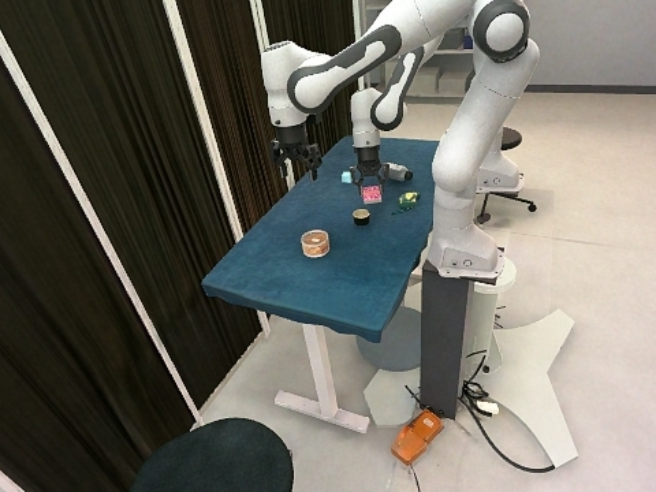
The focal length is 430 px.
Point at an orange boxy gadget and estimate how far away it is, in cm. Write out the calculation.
Location: (403, 450)
Edges: (398, 459), (435, 412)
Apparent size = √((435 - 398)² + (459 - 412)²) = 60 px
Physical size ≈ 22.4 cm
Distance from the camera = focal length · physical size / apparent size = 430 · 22.4 / 60 = 160.5 cm
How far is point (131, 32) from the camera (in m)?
1.16
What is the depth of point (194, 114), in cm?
142.5
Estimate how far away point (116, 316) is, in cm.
123.3
